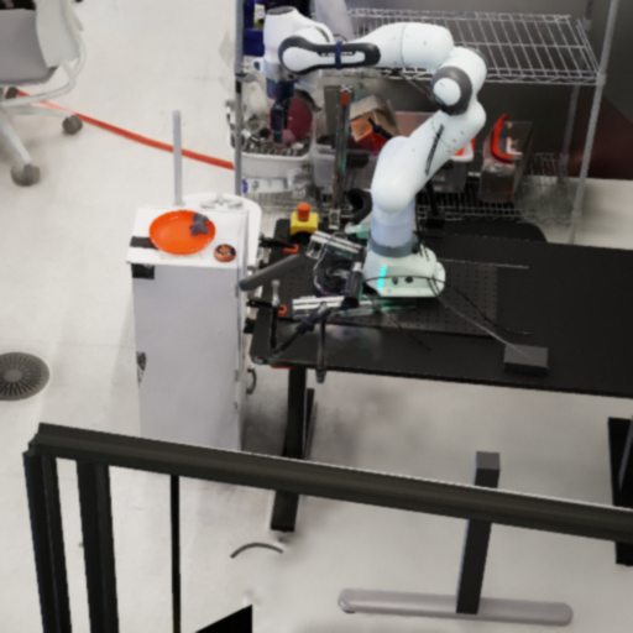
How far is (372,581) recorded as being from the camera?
458.0 centimetres

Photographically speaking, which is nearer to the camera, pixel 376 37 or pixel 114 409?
pixel 376 37

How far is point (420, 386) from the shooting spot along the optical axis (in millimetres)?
5194

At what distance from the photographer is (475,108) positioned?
3.977 metres

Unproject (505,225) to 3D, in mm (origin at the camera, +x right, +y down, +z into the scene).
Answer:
(663, -320, 5690)

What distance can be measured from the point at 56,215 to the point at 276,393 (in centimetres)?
120.2

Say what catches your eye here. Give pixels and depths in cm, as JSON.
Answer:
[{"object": "yellow emergency stop box", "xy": [298, 229], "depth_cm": 455.3}, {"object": "office chair", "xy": [50, 43], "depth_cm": 567.2}, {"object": "orange plate", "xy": [168, 235], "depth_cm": 441.1}]

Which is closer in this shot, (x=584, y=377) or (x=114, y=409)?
(x=584, y=377)

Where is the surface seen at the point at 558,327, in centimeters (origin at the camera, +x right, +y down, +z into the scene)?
(65.1, 2.8, 435.3)

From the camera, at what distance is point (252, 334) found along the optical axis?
14.069 ft

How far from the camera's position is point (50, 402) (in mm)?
5080

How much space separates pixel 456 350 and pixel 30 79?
218.8 centimetres

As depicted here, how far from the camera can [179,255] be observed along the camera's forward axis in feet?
14.265

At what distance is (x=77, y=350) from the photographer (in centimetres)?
526.6

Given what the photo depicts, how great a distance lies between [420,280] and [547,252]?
47.9 cm

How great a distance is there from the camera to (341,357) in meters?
4.231

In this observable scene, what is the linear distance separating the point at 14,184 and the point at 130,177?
0.425m

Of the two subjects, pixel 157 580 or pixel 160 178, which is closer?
pixel 157 580
